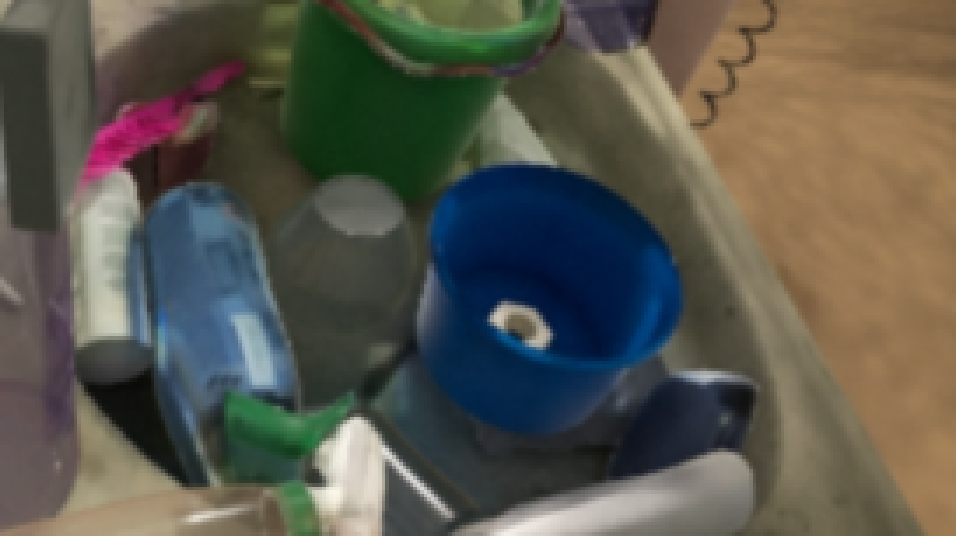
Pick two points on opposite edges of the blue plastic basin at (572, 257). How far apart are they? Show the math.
Actual size ≈ 17.5 cm
Edge pixels: (439, 384), (624, 199)
Apparent size = sqrt((624 - 439)^2 + (384 - 199)^2) = 262 px
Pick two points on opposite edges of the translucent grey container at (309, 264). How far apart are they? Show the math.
Actual size ≈ 10.8 cm
Edge pixels: (324, 182), (355, 335)
Apparent size = sqrt((355 - 324)^2 + (335 - 182)^2) = 156 px
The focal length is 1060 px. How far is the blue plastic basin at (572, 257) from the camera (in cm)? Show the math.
Depth = focal length * actual size / apparent size = 1060 * 17.5 / 262 = 70.8 cm
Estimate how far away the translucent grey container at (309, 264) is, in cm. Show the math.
Depth = focal length * actual size / apparent size = 1060 * 10.8 / 156 = 73.4 cm
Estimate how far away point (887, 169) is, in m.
2.362
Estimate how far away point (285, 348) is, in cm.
63.8
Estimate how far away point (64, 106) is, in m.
0.297
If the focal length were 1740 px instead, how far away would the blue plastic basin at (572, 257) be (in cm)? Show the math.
Depth = focal length * actual size / apparent size = 1740 * 17.5 / 262 = 116.2 cm
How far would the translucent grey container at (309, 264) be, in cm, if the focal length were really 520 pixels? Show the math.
Depth = focal length * actual size / apparent size = 520 * 10.8 / 156 = 36.0 cm
